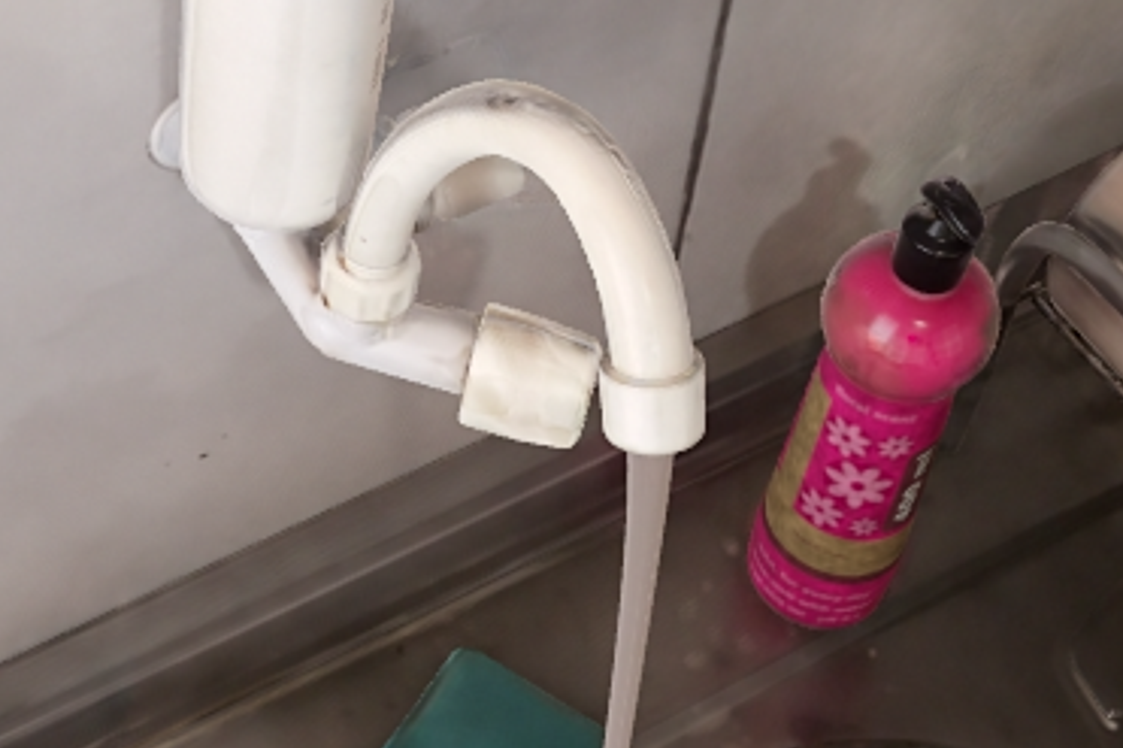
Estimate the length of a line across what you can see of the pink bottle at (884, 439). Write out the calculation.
True span: about 5.7 cm
Opposite edges: (797, 412), (935, 456)
Span in pixels = sqrt((935 - 797)^2 + (456 - 412)^2) = 145 px
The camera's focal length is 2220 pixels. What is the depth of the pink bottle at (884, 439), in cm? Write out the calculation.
Depth = focal length * true span / span in pixels = 2220 * 5.7 / 145 = 87.3 cm
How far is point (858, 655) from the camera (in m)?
1.00
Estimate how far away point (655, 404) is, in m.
0.52
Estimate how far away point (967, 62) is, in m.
0.99
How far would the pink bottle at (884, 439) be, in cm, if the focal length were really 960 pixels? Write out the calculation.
Depth = focal length * true span / span in pixels = 960 * 5.7 / 145 = 37.7 cm
